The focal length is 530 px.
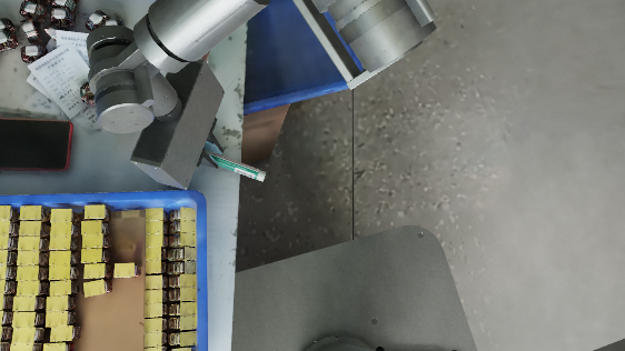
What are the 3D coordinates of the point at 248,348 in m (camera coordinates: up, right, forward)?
(-0.342, -0.127, 1.054)

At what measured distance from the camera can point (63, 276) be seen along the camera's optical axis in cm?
67.2

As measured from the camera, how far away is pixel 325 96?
66.26 inches

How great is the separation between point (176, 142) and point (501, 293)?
1.29 m

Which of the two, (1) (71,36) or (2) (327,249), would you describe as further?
(2) (327,249)

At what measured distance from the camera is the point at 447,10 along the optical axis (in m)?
1.85

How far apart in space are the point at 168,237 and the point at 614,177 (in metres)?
1.61

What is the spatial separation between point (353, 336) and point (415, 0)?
0.85m

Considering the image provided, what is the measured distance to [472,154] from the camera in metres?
1.73

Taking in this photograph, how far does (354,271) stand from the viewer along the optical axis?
3.705ft

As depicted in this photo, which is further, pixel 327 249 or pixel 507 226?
pixel 507 226

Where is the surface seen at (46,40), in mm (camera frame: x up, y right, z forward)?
(210, -413, 822)

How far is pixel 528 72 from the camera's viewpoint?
184.5 centimetres

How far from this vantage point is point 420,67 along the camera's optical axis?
1.77 m

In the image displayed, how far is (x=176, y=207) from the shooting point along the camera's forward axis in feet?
2.50

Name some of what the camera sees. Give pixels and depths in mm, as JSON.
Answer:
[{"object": "white paper slips", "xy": [63, 63], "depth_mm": 795}]

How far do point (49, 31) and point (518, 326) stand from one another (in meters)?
1.47

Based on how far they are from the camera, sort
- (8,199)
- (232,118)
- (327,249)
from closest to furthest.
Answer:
(8,199), (232,118), (327,249)
